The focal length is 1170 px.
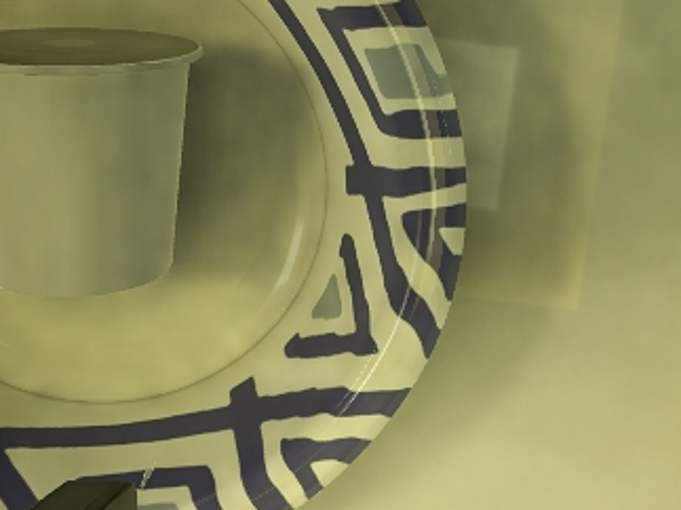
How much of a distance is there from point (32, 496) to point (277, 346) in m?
0.057

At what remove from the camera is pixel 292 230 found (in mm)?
258

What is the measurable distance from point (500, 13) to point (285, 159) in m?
0.057

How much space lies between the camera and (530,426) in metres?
0.268

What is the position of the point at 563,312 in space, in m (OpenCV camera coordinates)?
(0.051, 0.013, 0.264)

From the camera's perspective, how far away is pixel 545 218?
26.1 centimetres

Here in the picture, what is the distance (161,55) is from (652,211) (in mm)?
115

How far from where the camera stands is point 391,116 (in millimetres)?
222

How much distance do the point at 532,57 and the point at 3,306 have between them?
128 mm

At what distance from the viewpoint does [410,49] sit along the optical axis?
8.52 inches

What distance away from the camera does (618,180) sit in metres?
0.259

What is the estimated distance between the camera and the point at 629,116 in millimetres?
257

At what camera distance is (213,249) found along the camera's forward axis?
26.0cm

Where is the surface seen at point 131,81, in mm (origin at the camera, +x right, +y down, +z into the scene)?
(-37, -31, 212)
